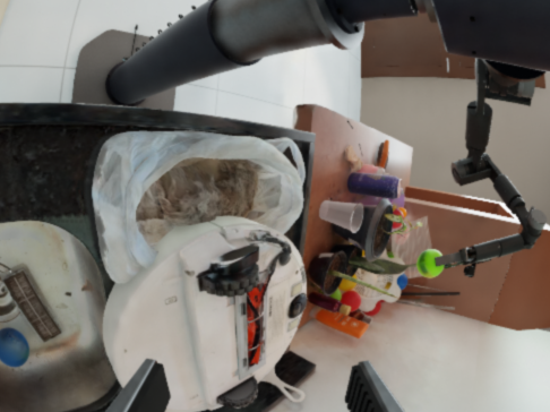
| range to the large black plant pot located at (367, 238) | 0.645 metres. |
| the lime ball located at (426, 259) depth (from camera) | 0.550 metres. |
| lens-to-white robot vacuum located at (189, 260) distance | 0.273 metres. |
| depth separation the white plastic bag located at (278, 199) to the small black pot located at (323, 272) | 0.202 metres. |
| nearest to cam (the spot at (338, 18)|the spot at (159, 74)) | The spot at (338, 18). |
